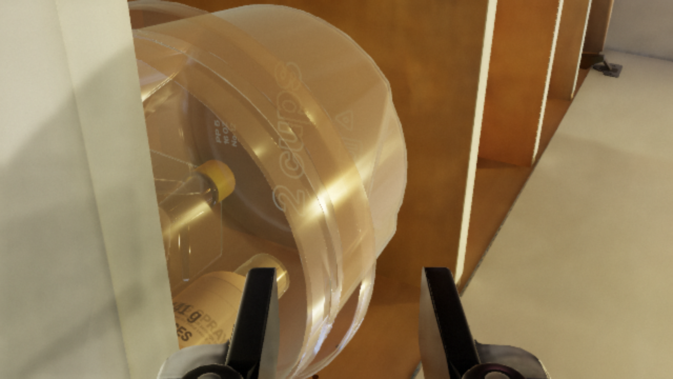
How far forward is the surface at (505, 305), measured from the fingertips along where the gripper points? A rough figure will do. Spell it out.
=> Ten inches.
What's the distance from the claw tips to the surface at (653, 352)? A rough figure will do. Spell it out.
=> Fourteen inches.
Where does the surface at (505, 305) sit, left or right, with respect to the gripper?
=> Right.
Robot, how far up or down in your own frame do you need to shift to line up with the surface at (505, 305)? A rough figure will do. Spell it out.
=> Seven inches down.
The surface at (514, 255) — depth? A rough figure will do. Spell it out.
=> Twenty inches.
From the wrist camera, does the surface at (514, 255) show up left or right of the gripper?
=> Right.
